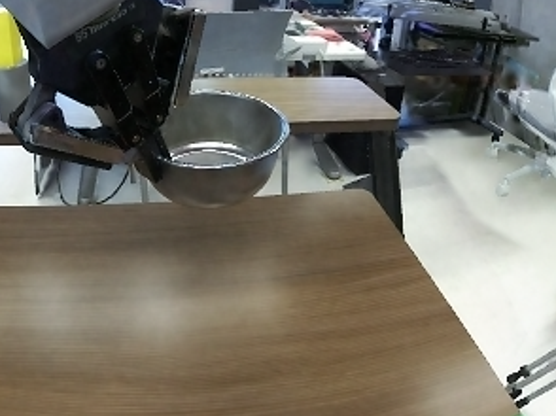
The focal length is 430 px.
What's nearer the camera in this picture, the spot at (101, 297) or the spot at (434, 231)? Answer in a sentence.
Answer: The spot at (101, 297) and the spot at (434, 231) differ in depth, and the closer of them is the spot at (101, 297).
Distance of the spot at (447, 225) from the lens? Answer in a sentence.
Answer: In camera coordinates, the spot at (447, 225) has a depth of 67.4 inches.
Tell me the distance from the viewpoint to the spot at (193, 288). Answer in a sentence.
Answer: The depth at the spot at (193, 288) is 16.6 inches.
Taking depth into account, what's the distance between the spot at (437, 235) and the spot at (447, 225)? Answer in a sentence.
Answer: The Euclidean distance from the spot at (437, 235) to the spot at (447, 225) measures 3.5 inches.
